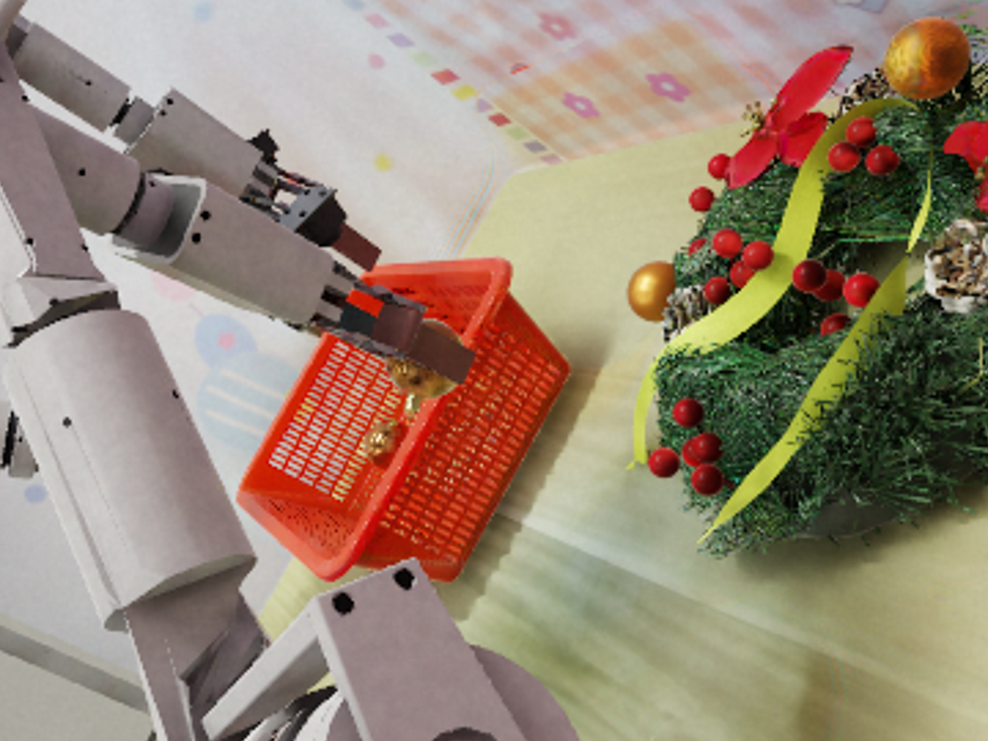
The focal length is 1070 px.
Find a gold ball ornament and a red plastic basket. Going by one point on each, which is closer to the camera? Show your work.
Gold ball ornament: pixel (918, 69), depth ~ 51.0 cm
Red plastic basket: pixel (443, 289), depth ~ 92.4 cm
Comparison: 51.0 < 92.4
Closer to the camera: gold ball ornament
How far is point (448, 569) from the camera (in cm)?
82.2
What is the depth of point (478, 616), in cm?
78.3
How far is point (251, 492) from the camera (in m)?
1.055
